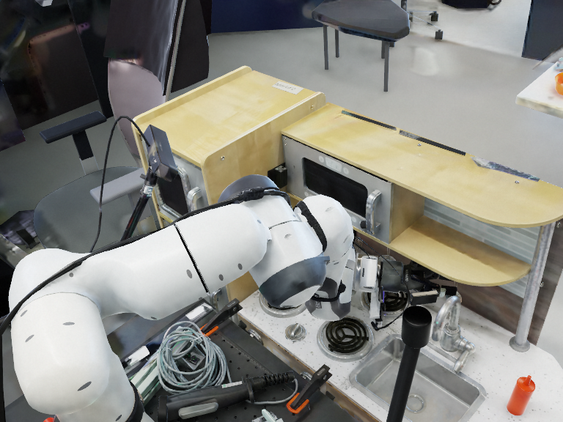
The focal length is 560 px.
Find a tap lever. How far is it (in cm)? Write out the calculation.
Position in the image: (468, 345)
Endpoints: (453, 368), (470, 342)
Apparent size = √((470 - 453)² + (368 - 342)²) = 31 px
True size ≈ 7.1 cm
Depth = focal length × true size / apparent size = 560 × 7.1 / 31 = 128.3 cm
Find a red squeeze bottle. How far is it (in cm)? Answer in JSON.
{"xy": [522, 395], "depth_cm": 111.2}
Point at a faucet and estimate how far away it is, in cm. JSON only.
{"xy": [454, 303], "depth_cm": 116.2}
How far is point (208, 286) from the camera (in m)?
0.753
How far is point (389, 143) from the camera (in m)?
1.232
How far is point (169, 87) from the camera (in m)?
1.758
